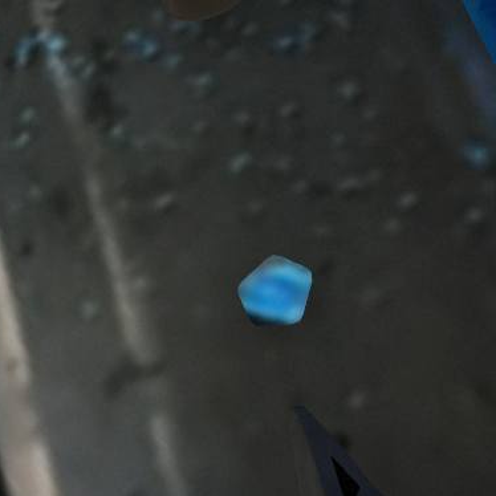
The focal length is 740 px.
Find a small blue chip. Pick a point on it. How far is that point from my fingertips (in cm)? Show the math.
Where the fingertips would meet: pixel (132, 415), depth ~ 10.7 cm
Small blue chip: pixel (265, 307), depth ~ 17.4 cm
Ahead = object depth - fingertip depth = 17.4 - 10.7 = 6.7 cm
Right of the fingertips ~ 2.9 cm
Down from the fingertips ~ -1.1 cm
Distance = sqrt(ahead**2 + right**2 + down**2) = sqrt(6.7**2 + 2.9**2 + (-1.1)**2) = 7.4 cm
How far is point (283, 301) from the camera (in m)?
0.173
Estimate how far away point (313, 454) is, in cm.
9.8
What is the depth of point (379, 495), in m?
0.092
